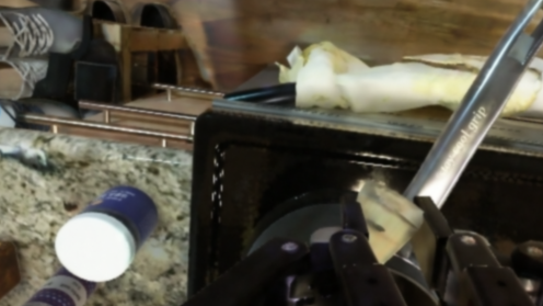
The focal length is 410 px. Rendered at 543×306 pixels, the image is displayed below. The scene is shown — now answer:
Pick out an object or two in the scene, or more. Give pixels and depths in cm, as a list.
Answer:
- black capped spice jar (64,283): 44.5 cm
- saucepan (436,167): 25.5 cm

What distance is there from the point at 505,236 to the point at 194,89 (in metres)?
0.714

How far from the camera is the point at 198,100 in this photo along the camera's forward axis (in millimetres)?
992

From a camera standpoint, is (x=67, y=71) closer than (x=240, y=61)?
Yes

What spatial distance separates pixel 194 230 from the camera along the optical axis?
401mm

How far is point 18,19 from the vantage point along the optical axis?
30.62 inches

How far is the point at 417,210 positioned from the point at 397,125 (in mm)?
270

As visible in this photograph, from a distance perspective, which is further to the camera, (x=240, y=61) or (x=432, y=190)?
(x=240, y=61)

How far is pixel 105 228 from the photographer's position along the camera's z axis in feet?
1.252

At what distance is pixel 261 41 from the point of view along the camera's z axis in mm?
1236

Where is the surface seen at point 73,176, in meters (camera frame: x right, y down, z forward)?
(-0.205, 0.026, 0.462)

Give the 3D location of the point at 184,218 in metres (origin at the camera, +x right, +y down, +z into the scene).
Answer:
(-0.095, 0.074, 0.465)

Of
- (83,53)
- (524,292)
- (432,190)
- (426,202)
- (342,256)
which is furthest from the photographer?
(83,53)

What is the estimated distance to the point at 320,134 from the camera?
366mm

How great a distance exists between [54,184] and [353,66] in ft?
1.426

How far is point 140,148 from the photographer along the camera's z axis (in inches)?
18.05

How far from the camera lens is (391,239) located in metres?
0.162

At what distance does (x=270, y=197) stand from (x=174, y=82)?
0.923 m
